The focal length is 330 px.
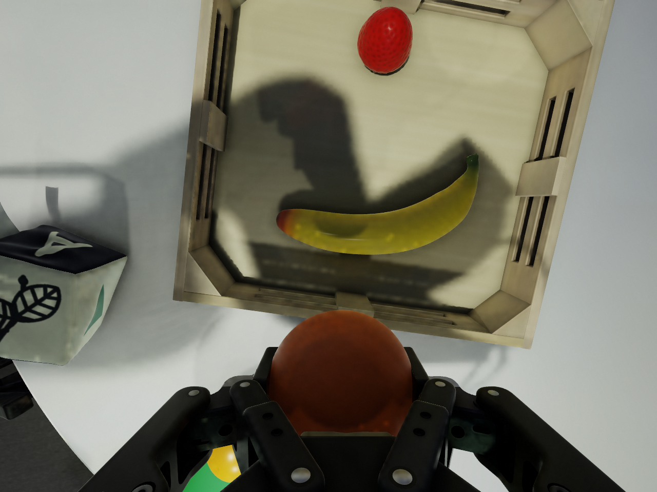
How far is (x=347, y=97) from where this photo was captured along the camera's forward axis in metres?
0.289

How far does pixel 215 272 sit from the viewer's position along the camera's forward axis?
279 millimetres

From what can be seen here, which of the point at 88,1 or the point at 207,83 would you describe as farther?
the point at 88,1

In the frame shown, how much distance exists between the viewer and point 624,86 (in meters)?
0.300

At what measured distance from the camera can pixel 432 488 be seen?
86 mm

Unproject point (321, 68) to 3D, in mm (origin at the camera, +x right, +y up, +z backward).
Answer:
(-7, 156, -286)

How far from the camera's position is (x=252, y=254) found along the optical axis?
30.6 centimetres

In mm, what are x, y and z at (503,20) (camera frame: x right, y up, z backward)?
(150, 194, -280)

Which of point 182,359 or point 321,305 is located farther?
point 182,359

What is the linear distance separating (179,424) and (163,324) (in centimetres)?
23.7

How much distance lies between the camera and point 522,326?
27.1 cm

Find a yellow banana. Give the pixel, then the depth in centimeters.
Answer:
(456, 205), 27.0 centimeters

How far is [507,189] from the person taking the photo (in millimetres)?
304

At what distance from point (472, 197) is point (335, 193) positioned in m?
0.118

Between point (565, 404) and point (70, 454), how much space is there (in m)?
1.512

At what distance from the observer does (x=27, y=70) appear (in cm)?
28.5

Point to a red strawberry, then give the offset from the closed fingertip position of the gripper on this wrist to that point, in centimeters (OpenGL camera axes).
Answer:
(375, 37), offset (3.0, 22.2, -6.3)

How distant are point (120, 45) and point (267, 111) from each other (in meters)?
0.139
